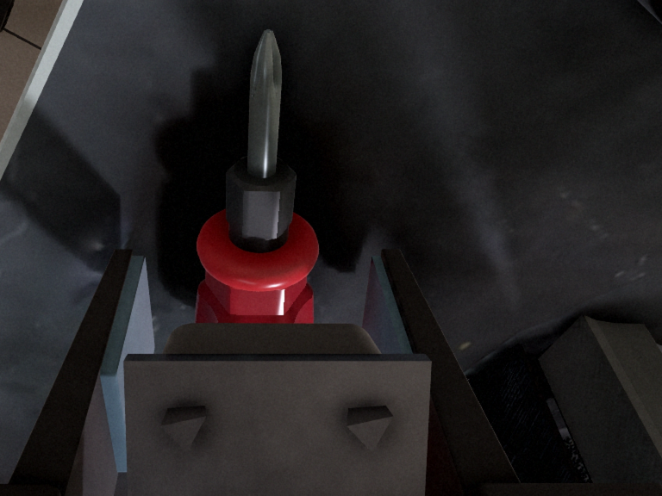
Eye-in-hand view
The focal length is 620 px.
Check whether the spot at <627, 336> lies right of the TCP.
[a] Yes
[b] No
a
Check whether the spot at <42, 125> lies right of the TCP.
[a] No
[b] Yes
a
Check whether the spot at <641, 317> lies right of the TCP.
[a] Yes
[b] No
a
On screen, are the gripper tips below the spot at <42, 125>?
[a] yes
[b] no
a
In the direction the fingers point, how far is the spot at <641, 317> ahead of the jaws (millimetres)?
17 mm
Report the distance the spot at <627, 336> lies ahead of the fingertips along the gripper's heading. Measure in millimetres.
10 mm
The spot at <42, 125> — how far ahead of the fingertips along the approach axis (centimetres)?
0.5 cm
